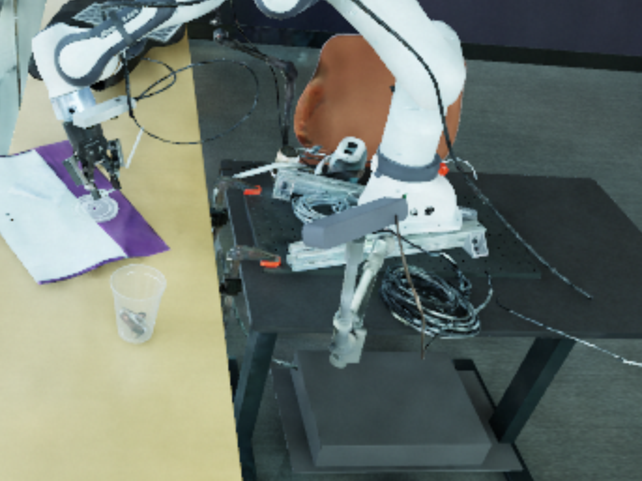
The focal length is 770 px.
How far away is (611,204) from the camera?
206.5cm

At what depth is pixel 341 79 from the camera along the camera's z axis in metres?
2.714

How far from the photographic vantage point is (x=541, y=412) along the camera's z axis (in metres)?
2.461

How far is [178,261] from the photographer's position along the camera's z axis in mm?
1531

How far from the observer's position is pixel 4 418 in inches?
44.49

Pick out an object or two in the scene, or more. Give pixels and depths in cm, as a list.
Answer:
- black cable (472,313): 153.5 cm
- clear plastic cup lid (96,216): 158.0 cm
- white-grey rounded housing (352,158): 183.4 cm

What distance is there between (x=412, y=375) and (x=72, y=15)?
4.968ft

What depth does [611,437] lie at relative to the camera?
243.7cm

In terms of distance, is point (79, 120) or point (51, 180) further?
point (51, 180)

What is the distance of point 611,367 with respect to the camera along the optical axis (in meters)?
2.706

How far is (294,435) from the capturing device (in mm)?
2124

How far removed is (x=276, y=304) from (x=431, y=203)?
0.407m

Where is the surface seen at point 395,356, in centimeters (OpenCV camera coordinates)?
(22.1, 34.9, 234.6)

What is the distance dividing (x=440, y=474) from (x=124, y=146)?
4.066 ft

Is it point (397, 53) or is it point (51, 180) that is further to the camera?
point (51, 180)

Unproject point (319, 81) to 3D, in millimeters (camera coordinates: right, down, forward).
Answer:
(-11, -543, 2687)

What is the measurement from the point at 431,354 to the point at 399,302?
0.908m

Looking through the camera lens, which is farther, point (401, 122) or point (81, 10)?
point (81, 10)
